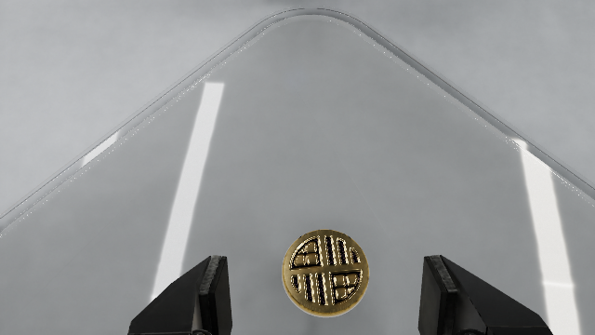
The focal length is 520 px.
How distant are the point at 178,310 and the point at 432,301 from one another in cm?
7.6

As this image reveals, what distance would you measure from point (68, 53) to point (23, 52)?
2.5 cm

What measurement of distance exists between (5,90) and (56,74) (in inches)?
1.07

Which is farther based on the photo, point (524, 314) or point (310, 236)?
point (310, 236)

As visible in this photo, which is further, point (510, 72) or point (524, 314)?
point (510, 72)

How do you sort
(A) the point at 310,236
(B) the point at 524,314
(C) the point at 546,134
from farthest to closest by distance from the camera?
(C) the point at 546,134 → (A) the point at 310,236 → (B) the point at 524,314

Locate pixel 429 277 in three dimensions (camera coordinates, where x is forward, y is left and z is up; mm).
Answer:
(161, -41, -34)

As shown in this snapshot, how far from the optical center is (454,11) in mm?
303

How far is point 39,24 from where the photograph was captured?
29.9cm

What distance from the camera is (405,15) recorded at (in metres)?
0.30

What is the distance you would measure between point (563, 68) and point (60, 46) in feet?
0.92

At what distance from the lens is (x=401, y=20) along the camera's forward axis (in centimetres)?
30.0

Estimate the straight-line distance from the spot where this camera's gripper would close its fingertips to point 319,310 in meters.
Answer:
0.02

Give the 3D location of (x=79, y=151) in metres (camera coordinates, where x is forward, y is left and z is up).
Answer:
(0.262, 0.110, 0.008)

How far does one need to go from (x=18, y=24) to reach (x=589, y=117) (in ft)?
1.05

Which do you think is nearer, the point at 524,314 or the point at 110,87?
the point at 524,314

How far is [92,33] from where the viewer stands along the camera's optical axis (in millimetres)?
296

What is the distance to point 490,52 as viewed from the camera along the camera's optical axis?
0.29 m

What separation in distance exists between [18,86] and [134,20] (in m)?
0.07

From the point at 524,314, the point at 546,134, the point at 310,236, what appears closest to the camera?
the point at 524,314

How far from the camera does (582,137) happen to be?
0.870 ft

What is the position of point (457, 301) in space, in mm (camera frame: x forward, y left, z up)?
(147, -45, -38)

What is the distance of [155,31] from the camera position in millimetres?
297

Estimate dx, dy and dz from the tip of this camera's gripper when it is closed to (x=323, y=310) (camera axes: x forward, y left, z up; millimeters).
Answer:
(19, -1, -14)

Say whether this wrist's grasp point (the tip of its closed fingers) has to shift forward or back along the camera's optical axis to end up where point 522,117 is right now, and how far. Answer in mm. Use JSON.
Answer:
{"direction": "forward", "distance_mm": 97}

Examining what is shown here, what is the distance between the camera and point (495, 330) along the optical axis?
0.12 meters

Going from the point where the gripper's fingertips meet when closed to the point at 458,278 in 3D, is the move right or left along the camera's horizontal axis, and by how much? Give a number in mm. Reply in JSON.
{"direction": "right", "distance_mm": 37}
